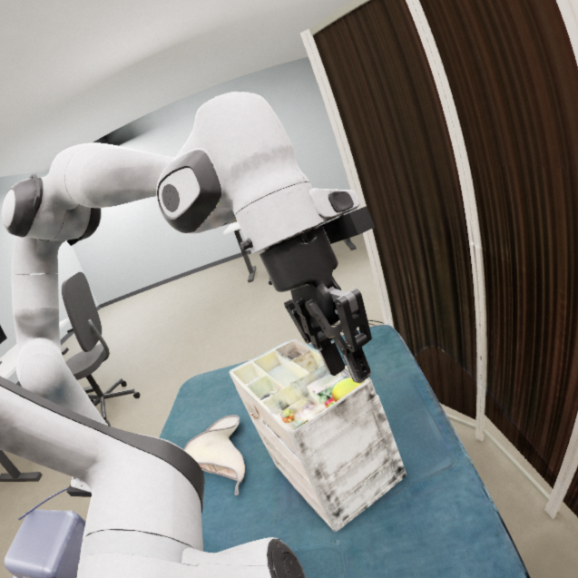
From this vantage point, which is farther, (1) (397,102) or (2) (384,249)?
(2) (384,249)

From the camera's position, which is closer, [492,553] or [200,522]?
[200,522]

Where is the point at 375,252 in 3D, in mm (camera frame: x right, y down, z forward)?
(337, -143, 1330)

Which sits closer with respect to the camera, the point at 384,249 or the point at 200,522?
the point at 200,522

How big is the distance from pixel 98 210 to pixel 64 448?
54.7 centimetres

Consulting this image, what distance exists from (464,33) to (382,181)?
59.8 centimetres

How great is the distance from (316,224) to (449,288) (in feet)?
3.075

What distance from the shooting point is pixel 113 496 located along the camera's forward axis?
0.651ft

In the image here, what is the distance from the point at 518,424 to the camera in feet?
3.141

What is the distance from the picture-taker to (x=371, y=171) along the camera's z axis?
1.165 m

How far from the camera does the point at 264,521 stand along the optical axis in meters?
0.517

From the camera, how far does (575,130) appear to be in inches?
17.86

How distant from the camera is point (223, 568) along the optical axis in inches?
7.11

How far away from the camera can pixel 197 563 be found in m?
0.175

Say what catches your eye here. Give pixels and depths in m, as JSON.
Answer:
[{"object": "white drawer organizer", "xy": [336, 455], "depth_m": 0.422}]

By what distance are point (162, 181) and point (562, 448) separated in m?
1.181

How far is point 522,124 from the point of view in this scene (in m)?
0.590

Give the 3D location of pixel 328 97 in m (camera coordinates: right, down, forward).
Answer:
(0.140, -0.698, 1.129)
